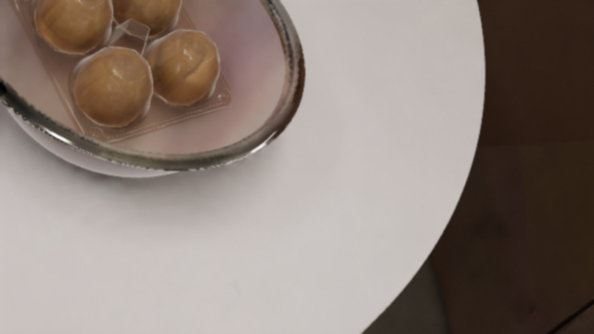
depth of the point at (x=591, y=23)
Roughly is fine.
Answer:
roughly 1.3 m
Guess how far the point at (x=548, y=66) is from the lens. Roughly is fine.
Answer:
roughly 1.4 m
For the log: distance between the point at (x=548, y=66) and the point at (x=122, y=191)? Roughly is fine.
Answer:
roughly 0.9 m
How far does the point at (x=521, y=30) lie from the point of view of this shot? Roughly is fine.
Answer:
roughly 1.4 m
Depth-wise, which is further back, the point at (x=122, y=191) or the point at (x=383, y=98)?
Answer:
the point at (x=383, y=98)
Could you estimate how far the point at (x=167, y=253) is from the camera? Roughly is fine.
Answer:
roughly 0.5 m
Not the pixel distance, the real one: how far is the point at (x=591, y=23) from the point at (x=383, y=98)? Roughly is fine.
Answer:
roughly 0.7 m
